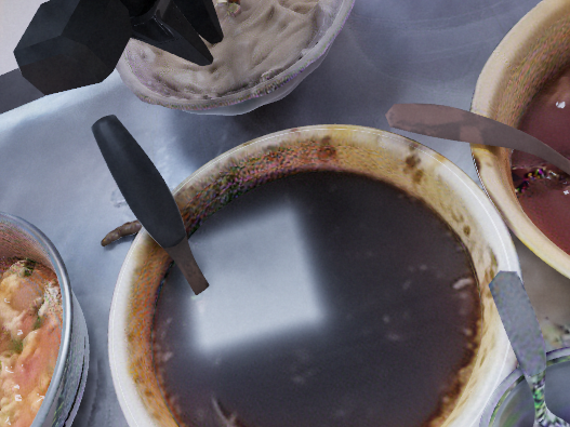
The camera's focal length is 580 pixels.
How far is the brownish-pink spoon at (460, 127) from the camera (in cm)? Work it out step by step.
Real size ≈ 10.4 cm
Edges: (390, 108), (563, 156)
Size in pixels = √((563 − 390)² + (156 − 108)²) = 180 px
Distance = focal length × real size ÷ size in pixels = 580 × 10.4 ÷ 180 = 33.5 cm
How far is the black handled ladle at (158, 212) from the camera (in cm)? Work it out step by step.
Real size ≈ 13.0 cm
Edges: (99, 117), (206, 288)
Size in pixels = √((206 − 99)² + (288 − 117)²) = 202 px
Distance = focal length × real size ÷ size in pixels = 580 × 13.0 ÷ 202 = 37.3 cm
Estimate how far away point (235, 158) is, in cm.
37.1
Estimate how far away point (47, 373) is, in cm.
39.6
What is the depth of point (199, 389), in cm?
33.8
